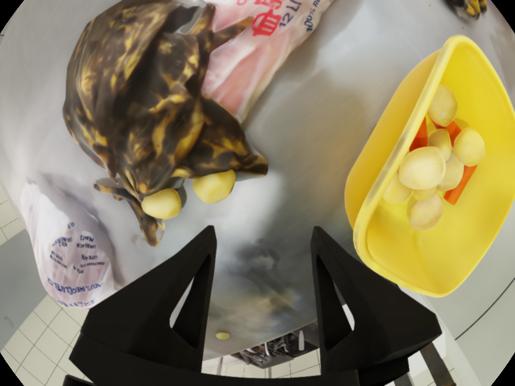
Is the yellow potato @ (426, 211) on the gripper's right or left side?
Right

Determine the left-right offset of the white printed shopping bag @ (84, 264) from the fingertips. (Unit: cm) Roughly is fine. Don't use digits.
Left twenty-two centimetres

Tell the distance of the fingers tips to point (106, 142). (Unit: cm) Roughly is fine. Don't use digits.
Sixteen centimetres

Is point (151, 214) found on the right side of the jaws from the camera's view?
Nope

Distance from the jaw tips to the yellow potato @ (426, 211) along the approach axis (cm)? Roughly is fine. Don't use digits.
Six centimetres

